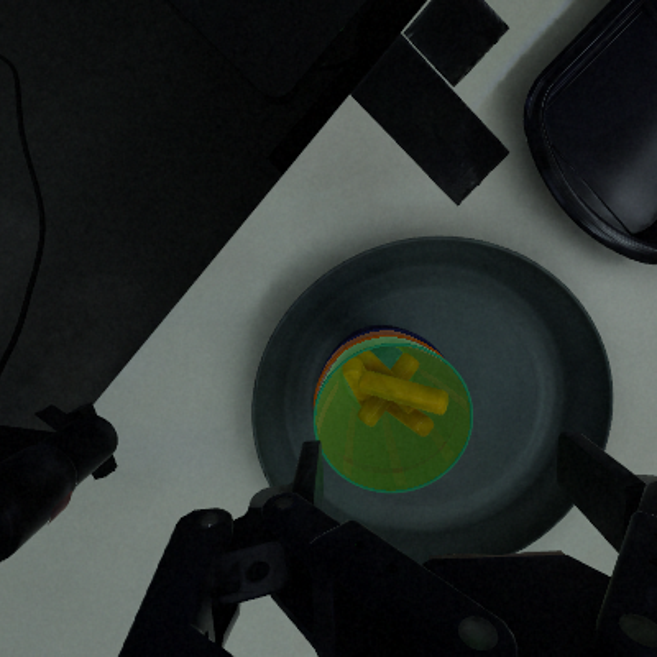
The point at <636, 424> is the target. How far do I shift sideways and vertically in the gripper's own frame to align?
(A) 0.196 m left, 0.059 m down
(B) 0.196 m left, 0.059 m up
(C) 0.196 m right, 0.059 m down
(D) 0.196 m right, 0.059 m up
C
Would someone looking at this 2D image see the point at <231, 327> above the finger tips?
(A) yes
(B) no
A
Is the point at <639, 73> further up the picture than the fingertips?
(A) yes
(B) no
A
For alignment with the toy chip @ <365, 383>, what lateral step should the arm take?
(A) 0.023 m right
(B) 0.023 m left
B
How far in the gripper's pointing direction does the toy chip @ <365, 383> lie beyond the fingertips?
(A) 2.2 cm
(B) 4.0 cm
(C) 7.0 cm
C
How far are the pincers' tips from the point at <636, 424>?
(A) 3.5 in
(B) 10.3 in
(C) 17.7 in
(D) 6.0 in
B
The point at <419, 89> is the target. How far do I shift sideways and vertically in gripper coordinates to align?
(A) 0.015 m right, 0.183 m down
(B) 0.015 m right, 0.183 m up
B
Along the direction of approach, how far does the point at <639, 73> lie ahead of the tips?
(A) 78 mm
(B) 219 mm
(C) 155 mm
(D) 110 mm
C
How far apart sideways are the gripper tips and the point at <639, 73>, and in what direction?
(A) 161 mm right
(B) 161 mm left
A
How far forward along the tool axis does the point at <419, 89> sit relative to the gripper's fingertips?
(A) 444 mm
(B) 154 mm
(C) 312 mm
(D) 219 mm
B
